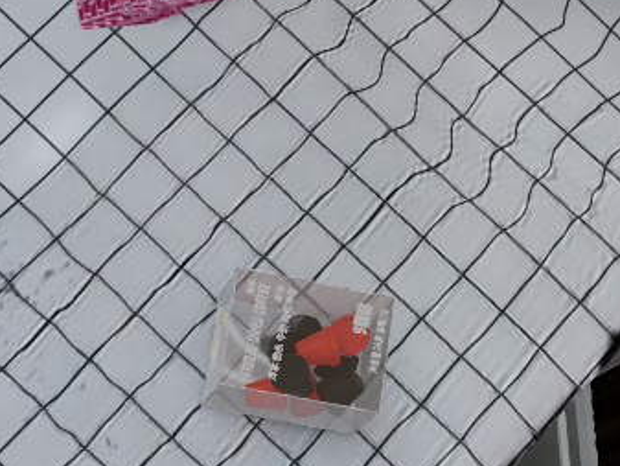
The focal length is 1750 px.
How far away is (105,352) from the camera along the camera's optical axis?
122.1 cm

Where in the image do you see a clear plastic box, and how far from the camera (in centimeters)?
(333, 343), 116.9 centimeters

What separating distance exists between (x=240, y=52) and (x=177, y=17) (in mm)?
53

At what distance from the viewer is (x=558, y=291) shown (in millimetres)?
1303

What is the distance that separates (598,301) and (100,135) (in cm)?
38.8

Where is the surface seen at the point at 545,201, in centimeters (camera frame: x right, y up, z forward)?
(17.7, 2.3, 131.7)

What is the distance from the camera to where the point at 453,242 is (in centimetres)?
129.7

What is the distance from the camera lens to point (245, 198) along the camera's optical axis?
50.14 inches

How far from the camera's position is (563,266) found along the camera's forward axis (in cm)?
130.9

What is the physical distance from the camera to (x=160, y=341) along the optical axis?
1.231 metres

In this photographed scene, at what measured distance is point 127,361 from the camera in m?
1.222

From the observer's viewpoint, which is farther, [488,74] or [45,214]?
[488,74]

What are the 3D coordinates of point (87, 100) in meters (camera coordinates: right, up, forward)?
(-0.160, 0.095, 1.269)

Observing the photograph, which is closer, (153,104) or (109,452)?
(109,452)

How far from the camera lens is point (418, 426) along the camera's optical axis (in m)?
1.252

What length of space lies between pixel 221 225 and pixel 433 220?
0.159 meters

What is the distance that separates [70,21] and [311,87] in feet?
0.600
